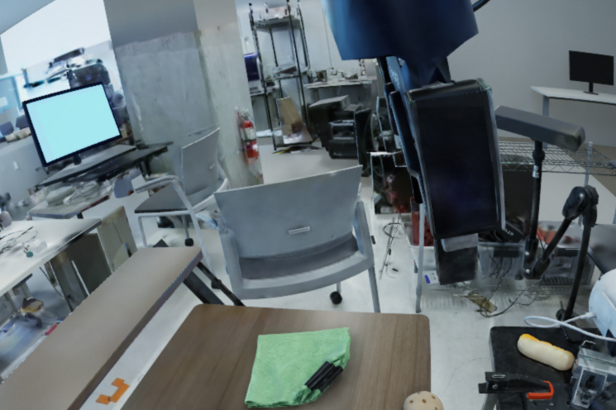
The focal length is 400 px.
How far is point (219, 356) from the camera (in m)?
0.648
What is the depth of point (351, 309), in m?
1.846
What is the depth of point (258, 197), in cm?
116.3
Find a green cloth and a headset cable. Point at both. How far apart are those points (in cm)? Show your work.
Green cloth: pixel (289, 361), depth ≈ 59.5 cm
Headset cable: pixel (589, 316), depth ≈ 41.0 cm
Offset across the image ≈ 40.7 cm
Depth offset = 59.5 - 41.0 = 18.5 cm
Distance = √(offset across the image² + depth offset²) = √(40.7² + 18.5²) = 44.7 cm
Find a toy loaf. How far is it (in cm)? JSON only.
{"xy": [534, 352], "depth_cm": 48.6}
